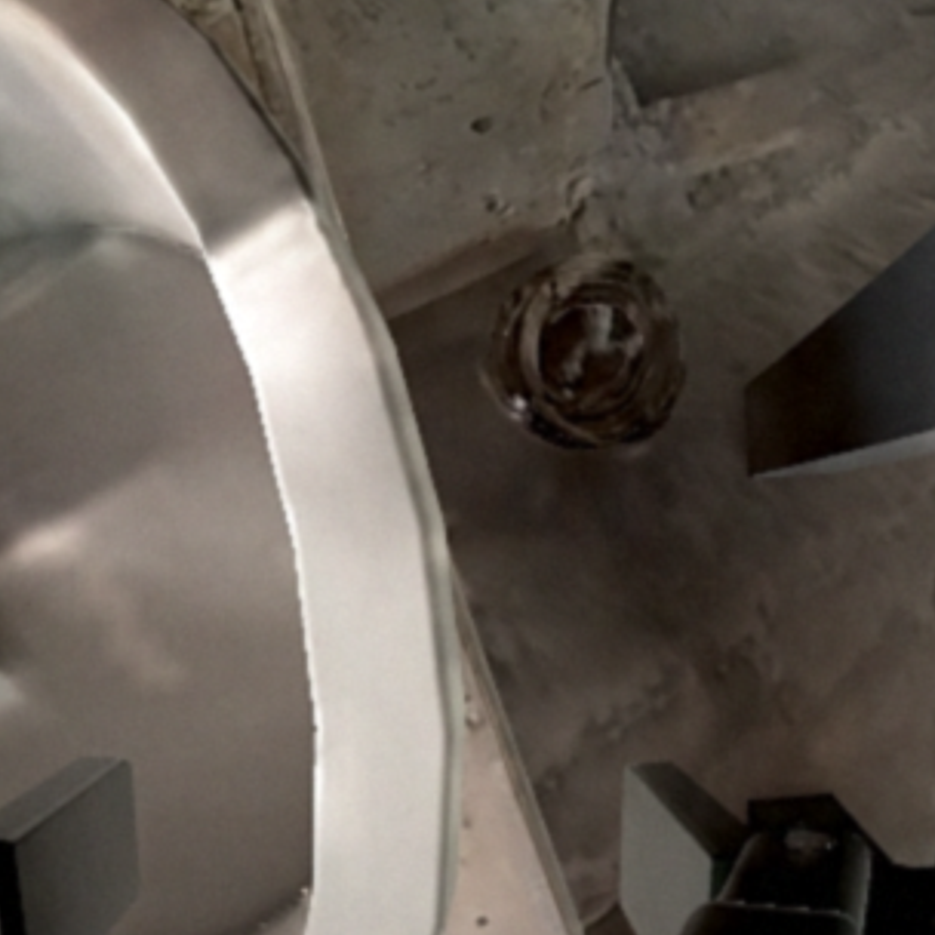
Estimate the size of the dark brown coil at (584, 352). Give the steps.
Physical size ~ 24.5 cm
Opposite edges: (489, 352), (685, 352)
Size in the image = 685 - 489 = 196 px
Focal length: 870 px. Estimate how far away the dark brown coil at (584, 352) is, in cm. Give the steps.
Depth = focal length * physical size / size in the image = 870 * 24.5 / 196 = 108.8 cm
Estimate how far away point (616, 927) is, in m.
1.041
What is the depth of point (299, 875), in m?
0.343
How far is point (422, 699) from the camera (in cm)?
14.2
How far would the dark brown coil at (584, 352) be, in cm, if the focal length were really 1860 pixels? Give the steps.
Depth = focal length * physical size / size in the image = 1860 * 24.5 / 196 = 232.5 cm
